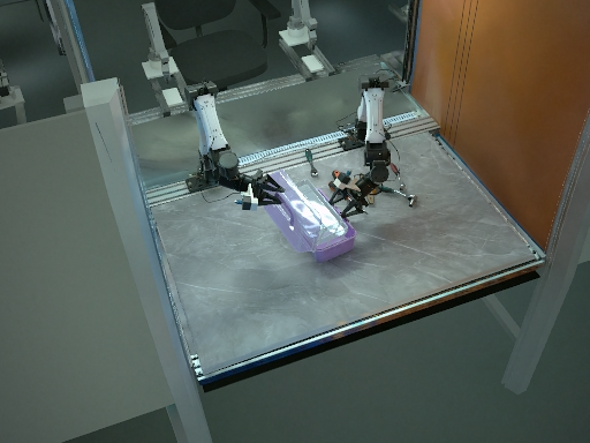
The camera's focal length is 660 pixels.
Can you measure the purple tool box near <319, 225> to the spot at <574, 99>? Measure in meters. Use a full sentence.
The distance of the purple tool box near <319, 225> from the spot at <574, 99> is about 0.80 m.

How far is it from the spot at <280, 125> over to the spot at <220, 144>? Measure in meters. Use a full sentence.
The distance of the spot at <280, 125> from the spot at <220, 144> is about 0.61 m.

Quick check: how far is the spot at <325, 129> from the spot at <181, 231>? Measure in meters. Use a full sentence.
distance from the spot at <325, 129> to the spot at <181, 231> is roughly 0.74 m

Find the distance between the purple tool box near <319, 225> and the camera. Measure in meters. Use a full sentence.
The range from the camera to the purple tool box near <319, 225> is 2.01 m.

